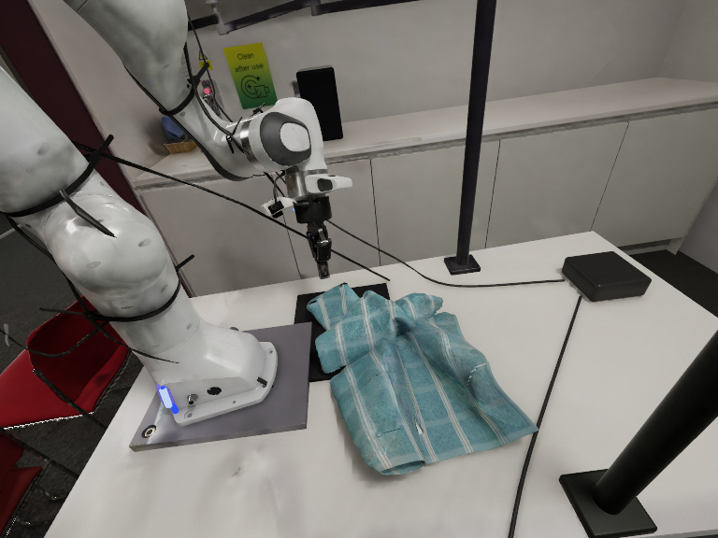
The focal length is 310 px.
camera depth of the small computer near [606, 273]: 70cm
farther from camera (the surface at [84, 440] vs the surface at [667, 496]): the surface at [84, 440]
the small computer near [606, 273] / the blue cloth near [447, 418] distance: 50cm
